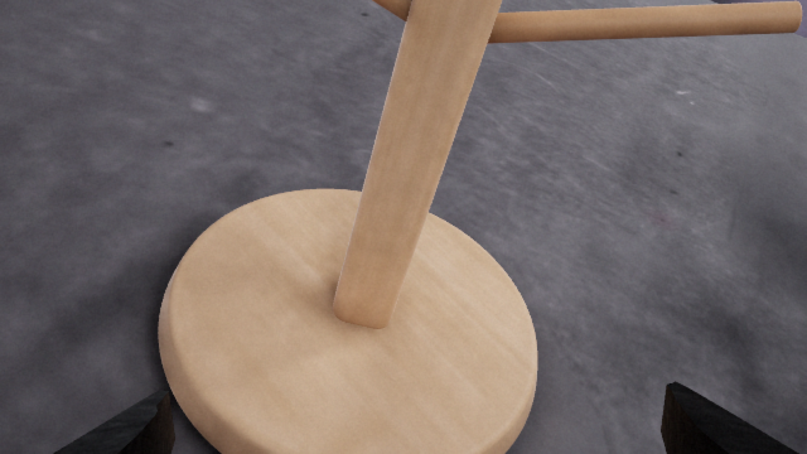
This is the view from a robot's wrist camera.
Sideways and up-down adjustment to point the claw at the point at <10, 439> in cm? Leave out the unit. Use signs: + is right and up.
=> (-12.9, -6.4)
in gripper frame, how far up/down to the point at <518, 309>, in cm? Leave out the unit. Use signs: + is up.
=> -6.0
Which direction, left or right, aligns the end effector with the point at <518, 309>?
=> right
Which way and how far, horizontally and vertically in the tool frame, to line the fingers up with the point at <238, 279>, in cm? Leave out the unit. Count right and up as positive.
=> (-6.8, -3.7)
